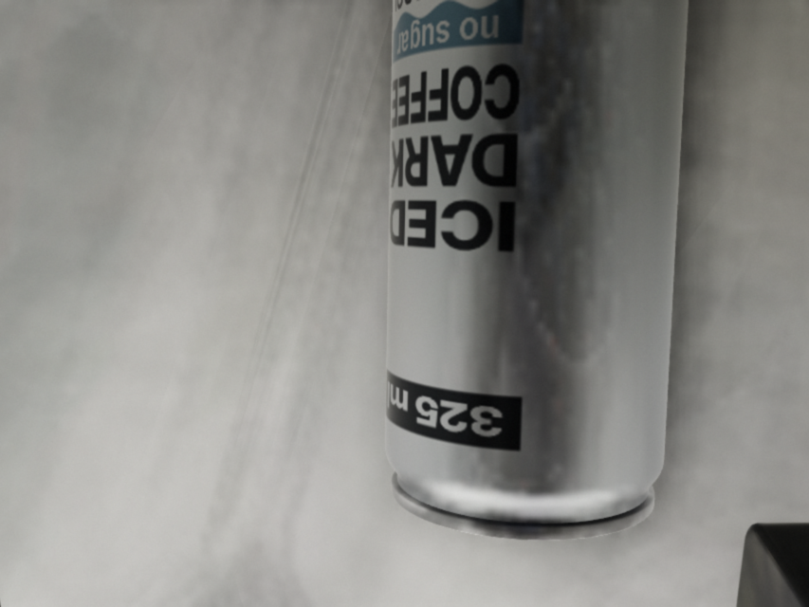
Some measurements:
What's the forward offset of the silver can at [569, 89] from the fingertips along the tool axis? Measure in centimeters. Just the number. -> 7.2
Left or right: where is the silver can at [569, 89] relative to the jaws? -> right
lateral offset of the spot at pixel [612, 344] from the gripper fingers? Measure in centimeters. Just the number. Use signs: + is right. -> +3.6
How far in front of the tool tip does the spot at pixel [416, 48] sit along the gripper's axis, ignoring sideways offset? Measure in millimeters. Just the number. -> 85
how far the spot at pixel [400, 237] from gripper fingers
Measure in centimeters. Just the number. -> 8.4
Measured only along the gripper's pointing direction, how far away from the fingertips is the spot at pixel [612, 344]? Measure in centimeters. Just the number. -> 6.6
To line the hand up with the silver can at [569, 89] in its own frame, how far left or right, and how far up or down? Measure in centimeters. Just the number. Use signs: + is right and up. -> [+2.8, +4.3]
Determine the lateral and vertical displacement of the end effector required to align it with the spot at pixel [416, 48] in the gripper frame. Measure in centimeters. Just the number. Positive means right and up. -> [+0.2, +5.0]
